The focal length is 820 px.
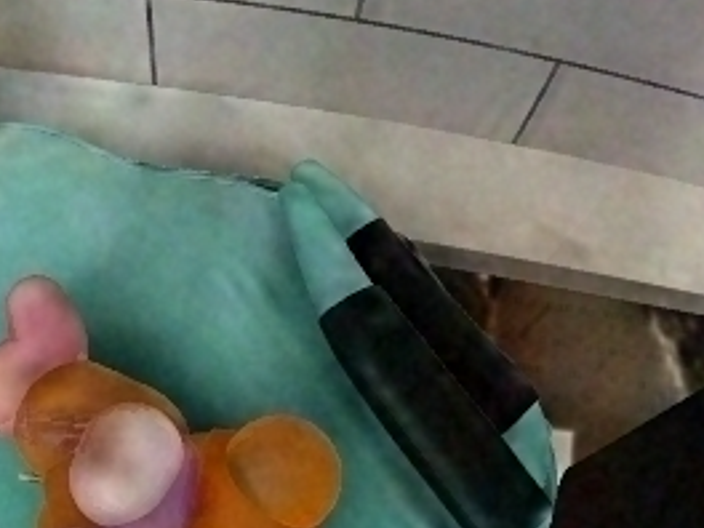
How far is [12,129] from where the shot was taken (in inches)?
6.90

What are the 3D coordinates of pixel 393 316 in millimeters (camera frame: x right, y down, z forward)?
(8, 10, 152)

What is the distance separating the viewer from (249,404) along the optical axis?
155 millimetres

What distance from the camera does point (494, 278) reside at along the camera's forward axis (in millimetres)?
198

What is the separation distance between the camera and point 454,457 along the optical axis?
0.460 ft

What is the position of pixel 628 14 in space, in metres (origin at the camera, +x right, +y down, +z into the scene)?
(0.063, -0.055, 0.173)

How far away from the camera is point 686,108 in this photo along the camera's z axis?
0.199 m

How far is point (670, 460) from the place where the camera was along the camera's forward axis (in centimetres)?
5.8

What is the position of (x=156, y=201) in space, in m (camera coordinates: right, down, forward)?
(-0.042, -0.014, 0.172)

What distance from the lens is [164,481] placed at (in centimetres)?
11.3

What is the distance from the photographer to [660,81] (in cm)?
19.2

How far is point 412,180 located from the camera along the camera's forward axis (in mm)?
212
